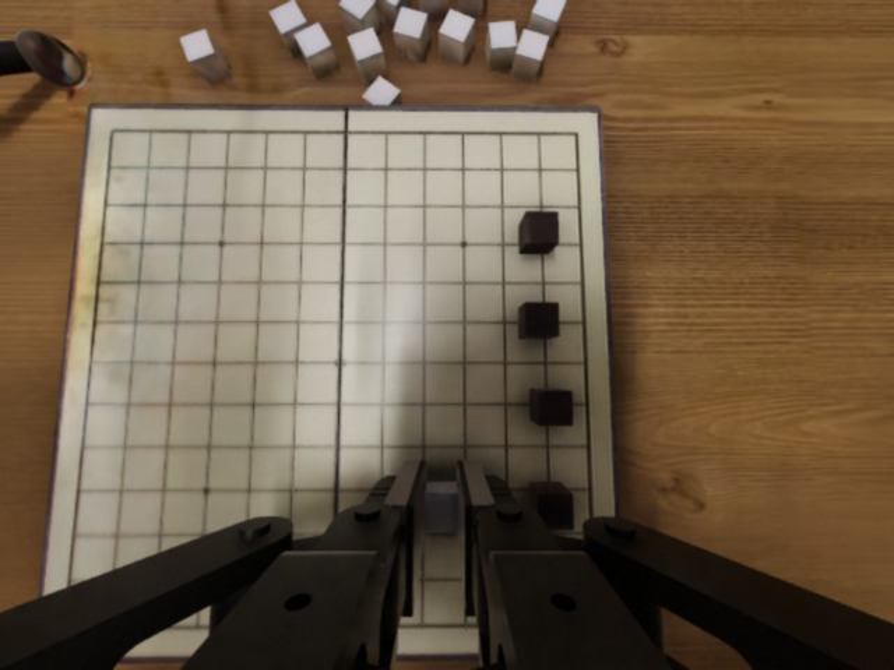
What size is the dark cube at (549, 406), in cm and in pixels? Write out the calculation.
Real size ≈ 1.3 cm
Edges: (529, 406), (572, 406)
Size in pixels = 572 − 529 = 43 px
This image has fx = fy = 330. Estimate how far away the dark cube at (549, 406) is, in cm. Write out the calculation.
Depth = focal length × real size ÷ size in pixels = 330 × 1.3 ÷ 43 = 10.0 cm
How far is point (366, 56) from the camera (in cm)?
12.8
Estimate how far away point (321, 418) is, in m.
0.111
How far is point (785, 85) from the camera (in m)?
0.141
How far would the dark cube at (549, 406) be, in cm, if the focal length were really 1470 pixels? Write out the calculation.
Depth = focal length × real size ÷ size in pixels = 1470 × 1.3 ÷ 43 = 44.4 cm
